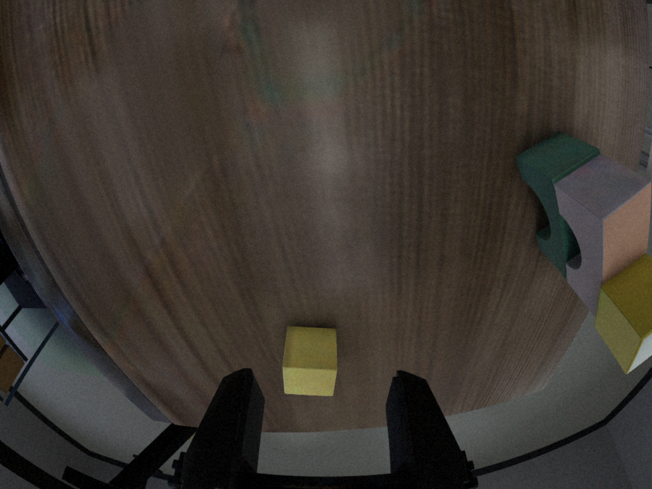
| L/R offset from the fingertips to the arch block at pixel column 595, row 188 | Right: 3.8 inches |
| required lateral move for the green arch block at pixel column 539, row 162 | Right |
| Tool tip up/down in camera frame to the arch block at pixel column 595, row 188 | Up |
| the point at column 358, row 428 left or right of hand | Right |
| Tool tip up/down in camera frame to the point at column 286, row 409 | Down |
